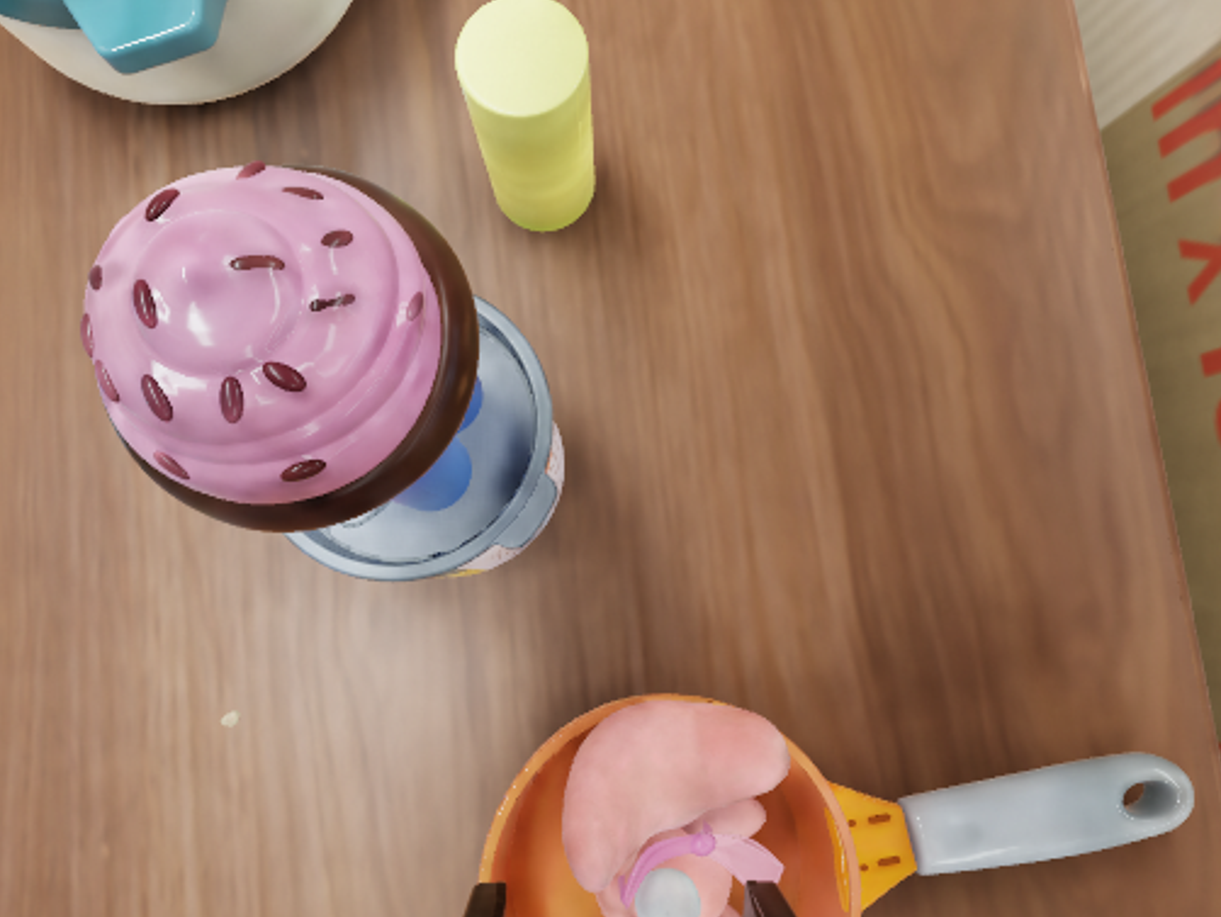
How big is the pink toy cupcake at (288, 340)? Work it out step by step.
True size ≈ 4.6 cm
Edge pixels: (104, 407), (466, 277)
Apparent size = sqrt((466 - 104)^2 + (407 - 277)^2) = 385 px
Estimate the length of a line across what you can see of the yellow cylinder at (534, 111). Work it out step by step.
True size ≈ 2.9 cm
Edge pixels: (469, 116), (590, 108)
Apparent size = sqrt((590 - 469)^2 + (116 - 108)^2) = 121 px
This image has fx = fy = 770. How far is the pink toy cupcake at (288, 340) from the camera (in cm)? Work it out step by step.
Distance from the camera = focal length * true size / apparent size = 770 * 4.6 / 385 = 9.2 cm
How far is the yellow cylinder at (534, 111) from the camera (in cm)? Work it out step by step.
Distance from the camera = focal length * true size / apparent size = 770 * 2.9 / 121 = 18.5 cm
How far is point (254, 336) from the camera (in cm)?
8.3
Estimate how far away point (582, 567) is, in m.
0.218
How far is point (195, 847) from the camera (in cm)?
21.2
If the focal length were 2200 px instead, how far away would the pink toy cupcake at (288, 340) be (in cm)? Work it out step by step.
Distance from the camera = focal length * true size / apparent size = 2200 * 4.6 / 385 = 26.3 cm
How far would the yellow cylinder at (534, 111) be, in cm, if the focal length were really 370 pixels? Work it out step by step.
Distance from the camera = focal length * true size / apparent size = 370 * 2.9 / 121 = 8.9 cm
